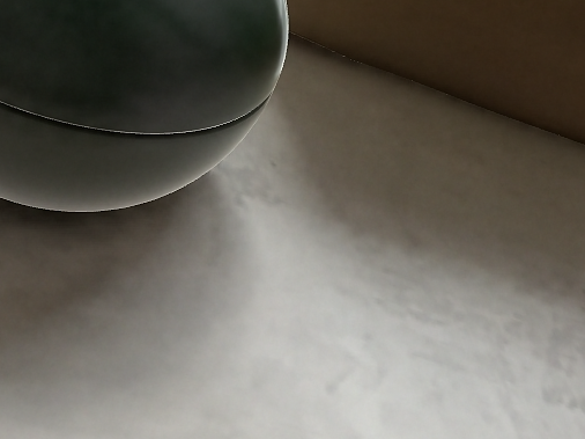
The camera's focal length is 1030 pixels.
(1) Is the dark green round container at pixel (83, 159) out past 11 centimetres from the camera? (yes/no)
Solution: Yes
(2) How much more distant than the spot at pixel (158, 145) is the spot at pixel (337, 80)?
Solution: I'd say 9.4 centimetres.
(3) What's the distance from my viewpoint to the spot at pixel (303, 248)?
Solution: 20.3 centimetres from the camera.
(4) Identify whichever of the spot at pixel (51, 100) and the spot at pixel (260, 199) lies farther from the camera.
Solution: It's the spot at pixel (260, 199).
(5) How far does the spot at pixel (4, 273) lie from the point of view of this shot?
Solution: Approximately 17.0 centimetres.
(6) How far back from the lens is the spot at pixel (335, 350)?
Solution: It's 18.4 centimetres away.
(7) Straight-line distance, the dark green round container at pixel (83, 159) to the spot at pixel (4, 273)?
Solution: Straight line: 2.5 centimetres.
